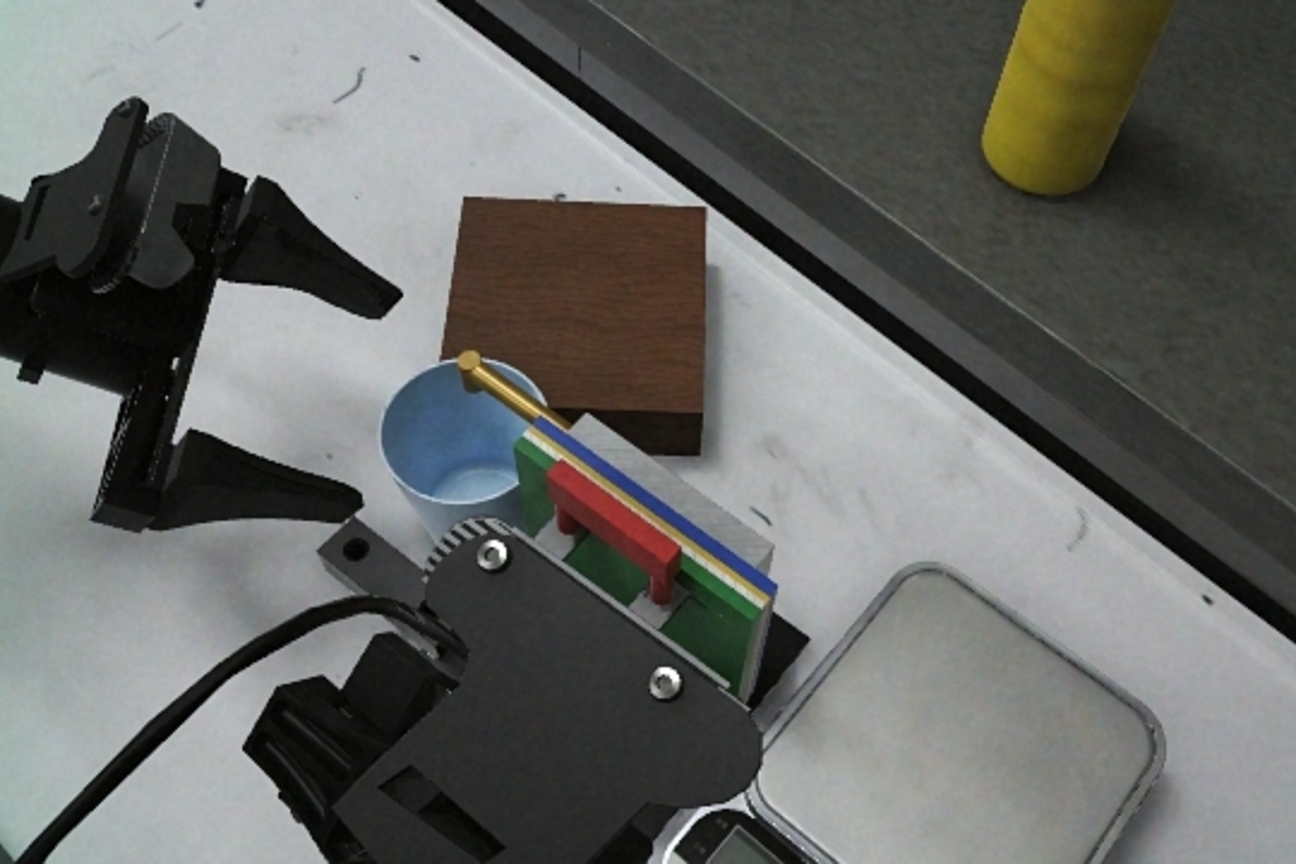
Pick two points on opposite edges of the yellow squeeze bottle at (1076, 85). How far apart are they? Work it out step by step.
Real size ≈ 6.1 cm
Edges: (1008, 54), (1127, 108)
Apparent size = sqrt((1127 - 1008)^2 + (108 - 54)^2) = 131 px
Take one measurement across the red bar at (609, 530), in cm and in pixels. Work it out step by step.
Real size ≈ 5.9 cm
Edges: (547, 484), (674, 579)
Apparent size = sqrt((674 - 547)^2 + (579 - 484)^2) = 159 px
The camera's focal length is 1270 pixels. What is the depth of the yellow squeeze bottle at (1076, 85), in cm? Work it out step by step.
Depth = focal length * real size / apparent size = 1270 * 6.1 / 131 = 59.1 cm
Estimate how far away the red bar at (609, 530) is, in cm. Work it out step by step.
Depth = focal length * real size / apparent size = 1270 * 5.9 / 159 = 47.1 cm
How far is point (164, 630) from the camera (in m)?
0.589
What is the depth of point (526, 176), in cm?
74.4
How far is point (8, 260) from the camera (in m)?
0.442
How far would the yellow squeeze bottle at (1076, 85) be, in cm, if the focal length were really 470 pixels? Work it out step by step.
Depth = focal length * real size / apparent size = 470 * 6.1 / 131 = 21.9 cm
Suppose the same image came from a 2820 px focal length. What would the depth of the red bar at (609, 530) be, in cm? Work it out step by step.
Depth = focal length * real size / apparent size = 2820 * 5.9 / 159 = 104.6 cm
